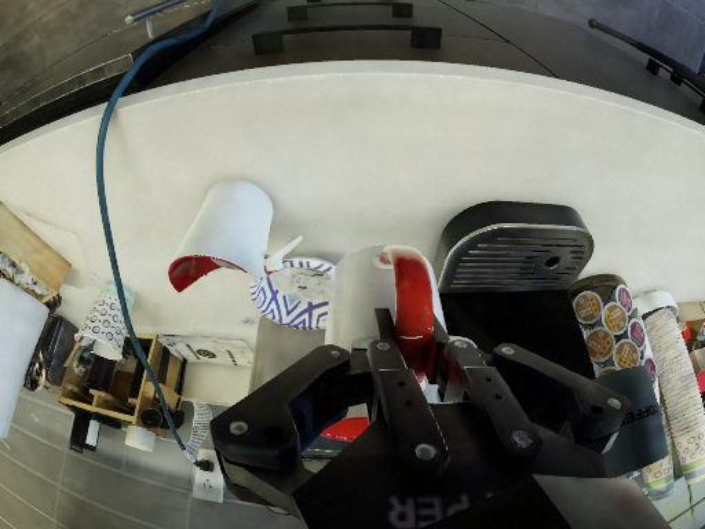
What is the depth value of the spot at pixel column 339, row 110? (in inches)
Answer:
10.6 inches
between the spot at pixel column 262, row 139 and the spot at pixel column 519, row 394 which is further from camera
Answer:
The spot at pixel column 262, row 139
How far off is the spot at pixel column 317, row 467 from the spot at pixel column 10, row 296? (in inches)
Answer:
25.6 inches
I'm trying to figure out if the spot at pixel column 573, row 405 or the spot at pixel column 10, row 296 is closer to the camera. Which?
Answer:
The spot at pixel column 573, row 405
